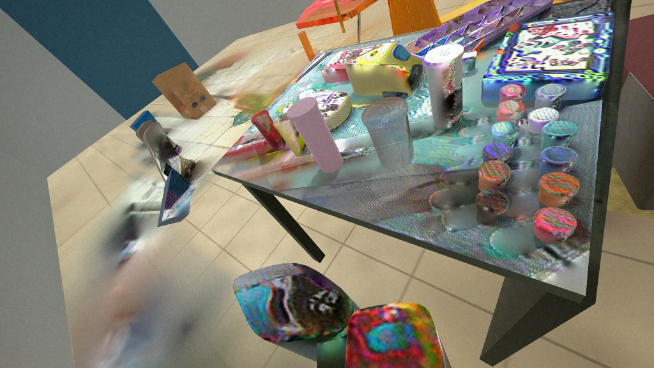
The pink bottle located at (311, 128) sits 0.402 m from the camera.
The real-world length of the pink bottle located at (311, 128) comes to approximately 0.139 m.
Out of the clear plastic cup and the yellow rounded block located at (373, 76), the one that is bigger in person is the yellow rounded block.
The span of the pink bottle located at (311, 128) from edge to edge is 0.046 m.
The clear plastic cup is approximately 0.060 m in width.
